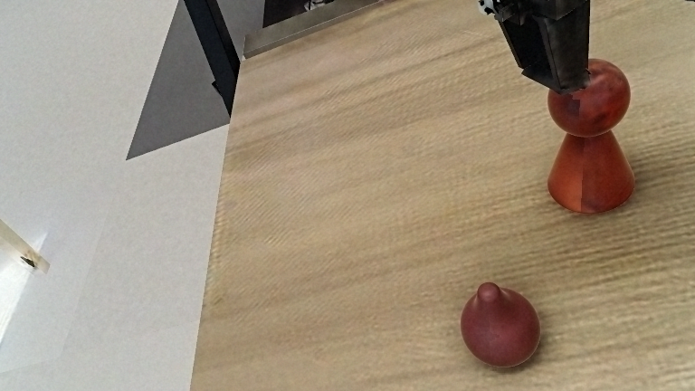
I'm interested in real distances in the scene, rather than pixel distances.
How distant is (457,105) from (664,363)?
18.5cm

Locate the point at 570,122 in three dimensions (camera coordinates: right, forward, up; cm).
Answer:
(9.1, 20.8, 3.0)

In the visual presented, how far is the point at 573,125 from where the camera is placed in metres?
0.208

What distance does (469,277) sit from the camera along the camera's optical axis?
9.62 inches

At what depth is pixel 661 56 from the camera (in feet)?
0.945

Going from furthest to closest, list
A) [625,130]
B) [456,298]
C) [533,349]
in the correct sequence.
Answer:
[625,130] > [456,298] > [533,349]

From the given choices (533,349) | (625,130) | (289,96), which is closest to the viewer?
(533,349)

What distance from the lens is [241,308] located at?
283 millimetres

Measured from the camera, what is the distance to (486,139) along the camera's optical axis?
0.296 metres

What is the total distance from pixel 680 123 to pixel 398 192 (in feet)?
0.485

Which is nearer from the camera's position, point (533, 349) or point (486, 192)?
point (533, 349)

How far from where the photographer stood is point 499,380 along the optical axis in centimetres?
21.0

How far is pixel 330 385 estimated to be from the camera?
23.5 centimetres

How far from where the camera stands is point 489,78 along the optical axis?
329 mm

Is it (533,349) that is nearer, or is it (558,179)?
(533,349)

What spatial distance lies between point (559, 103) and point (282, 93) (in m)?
0.245

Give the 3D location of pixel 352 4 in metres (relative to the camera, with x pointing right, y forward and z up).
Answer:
(0.004, 0.457, 0.172)

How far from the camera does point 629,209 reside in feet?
0.777

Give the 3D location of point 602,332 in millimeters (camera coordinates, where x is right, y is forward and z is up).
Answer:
(104, 207, -56)

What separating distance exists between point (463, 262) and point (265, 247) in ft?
0.393

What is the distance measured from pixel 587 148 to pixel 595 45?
0.406ft

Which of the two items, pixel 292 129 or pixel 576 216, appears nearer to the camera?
pixel 576 216

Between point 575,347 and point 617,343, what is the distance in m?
0.016
